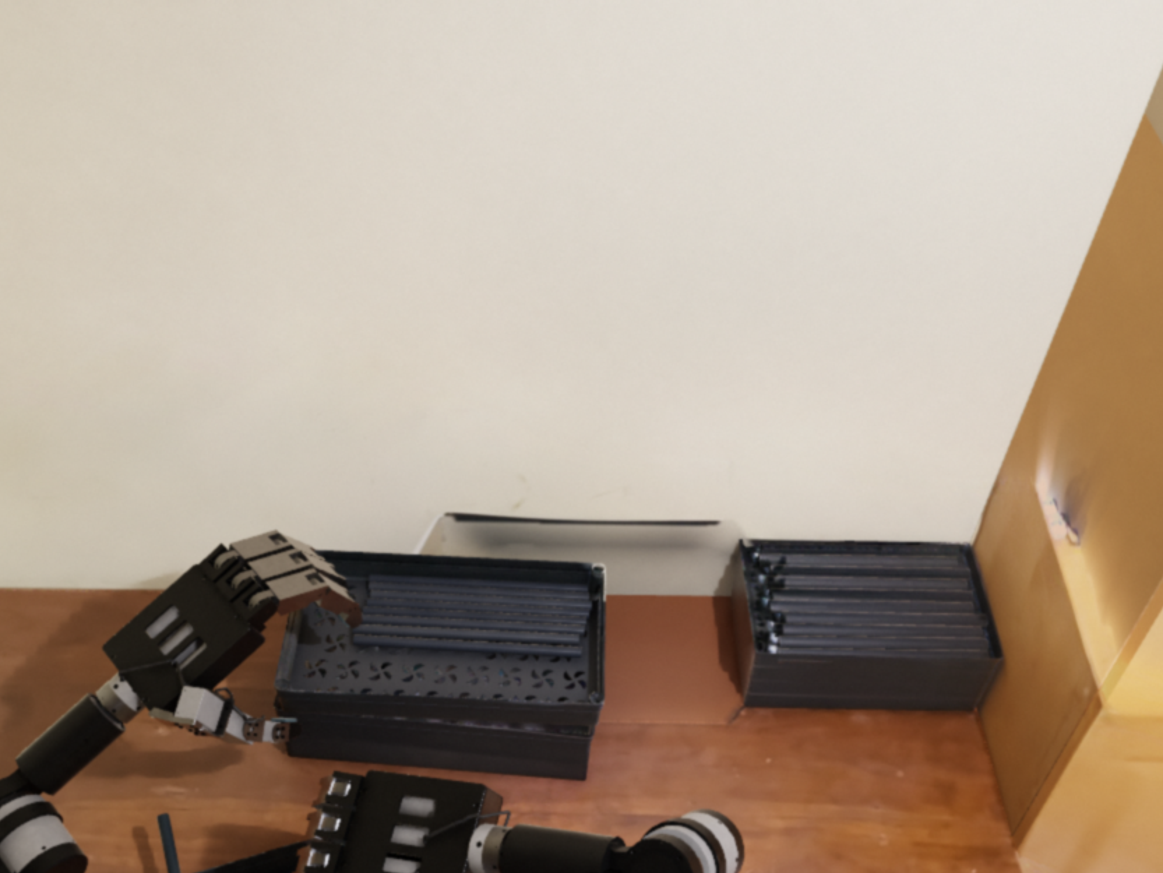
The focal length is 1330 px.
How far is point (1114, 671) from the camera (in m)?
1.254
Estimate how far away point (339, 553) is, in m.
1.535
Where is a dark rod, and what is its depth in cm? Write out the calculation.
Location: (539, 651)
Edge pixels: (353, 639), (580, 652)
Apparent size = √((580 - 353)² + (652 - 639)²) = 227 px
Actual size ≈ 25.5 cm
Distance from the camera = focal length × actual size / apparent size = 1330 × 25.5 / 227 = 149.4 cm
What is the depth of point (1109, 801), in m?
1.411
